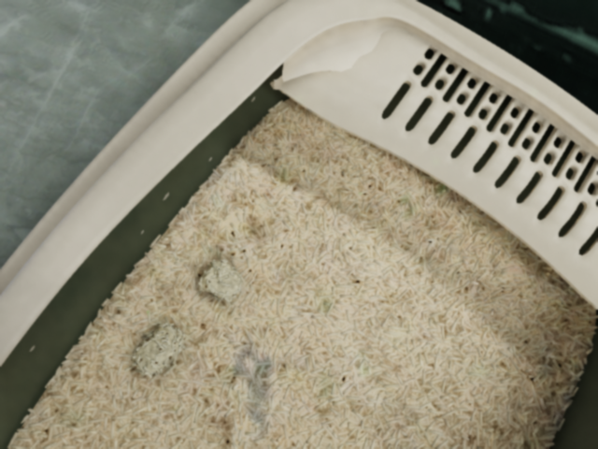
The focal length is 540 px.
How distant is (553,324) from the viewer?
304mm

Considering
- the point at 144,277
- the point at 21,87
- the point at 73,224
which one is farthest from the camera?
the point at 21,87

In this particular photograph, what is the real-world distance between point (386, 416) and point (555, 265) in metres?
0.114

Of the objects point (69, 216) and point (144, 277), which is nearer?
point (69, 216)

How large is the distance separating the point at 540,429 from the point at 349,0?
0.238m

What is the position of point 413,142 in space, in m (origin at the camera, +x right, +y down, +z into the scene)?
(0.053, -0.038, 0.253)

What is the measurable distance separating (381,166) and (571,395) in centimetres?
16.1

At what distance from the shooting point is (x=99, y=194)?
0.602 feet

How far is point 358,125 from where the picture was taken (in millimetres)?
255

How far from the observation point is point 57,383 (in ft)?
0.867

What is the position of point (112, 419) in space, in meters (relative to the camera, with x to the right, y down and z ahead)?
(-0.091, 0.095, 0.264)

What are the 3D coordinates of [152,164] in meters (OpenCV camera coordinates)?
(-0.052, -0.022, 0.194)

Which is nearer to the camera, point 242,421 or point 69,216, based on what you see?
point 69,216

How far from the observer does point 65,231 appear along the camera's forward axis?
0.176 metres

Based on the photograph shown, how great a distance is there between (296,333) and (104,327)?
0.098 m

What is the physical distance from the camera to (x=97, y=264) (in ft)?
0.824

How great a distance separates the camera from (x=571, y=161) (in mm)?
252

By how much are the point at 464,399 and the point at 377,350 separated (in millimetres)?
53

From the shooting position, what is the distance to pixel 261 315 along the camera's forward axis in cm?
28.6

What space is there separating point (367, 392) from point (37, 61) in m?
0.258

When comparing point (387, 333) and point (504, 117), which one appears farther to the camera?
point (387, 333)

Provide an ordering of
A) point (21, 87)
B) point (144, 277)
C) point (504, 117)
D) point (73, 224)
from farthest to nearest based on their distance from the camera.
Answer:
point (21, 87) → point (144, 277) → point (504, 117) → point (73, 224)

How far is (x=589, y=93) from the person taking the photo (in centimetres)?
34.4
